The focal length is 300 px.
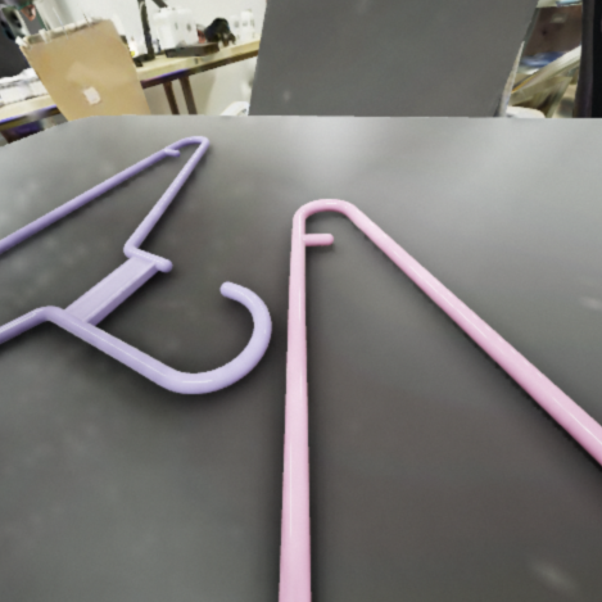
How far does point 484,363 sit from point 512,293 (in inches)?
1.60

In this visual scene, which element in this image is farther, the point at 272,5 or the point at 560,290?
the point at 272,5

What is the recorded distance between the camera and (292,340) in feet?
0.364

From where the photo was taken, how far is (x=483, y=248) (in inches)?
6.18

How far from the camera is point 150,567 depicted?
0.243 ft

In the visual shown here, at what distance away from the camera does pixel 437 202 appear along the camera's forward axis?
18.8 centimetres

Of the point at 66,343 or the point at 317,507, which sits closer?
the point at 317,507

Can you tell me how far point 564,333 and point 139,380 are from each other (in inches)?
6.18

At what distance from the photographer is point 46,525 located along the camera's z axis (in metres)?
0.079

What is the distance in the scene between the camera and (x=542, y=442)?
97mm

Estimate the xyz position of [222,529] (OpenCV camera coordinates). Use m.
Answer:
(-0.022, 0.061, 0.080)

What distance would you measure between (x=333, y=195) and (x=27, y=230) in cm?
20.9

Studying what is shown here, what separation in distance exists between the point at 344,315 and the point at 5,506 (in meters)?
0.129

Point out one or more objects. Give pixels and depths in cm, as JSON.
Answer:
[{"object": "light purple coat hanger", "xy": [177, 381], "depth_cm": 10.1}]

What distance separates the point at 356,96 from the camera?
0.537 meters

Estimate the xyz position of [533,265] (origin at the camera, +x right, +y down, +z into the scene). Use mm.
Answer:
(100, -17, 148)

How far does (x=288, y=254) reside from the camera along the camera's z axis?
0.523 feet
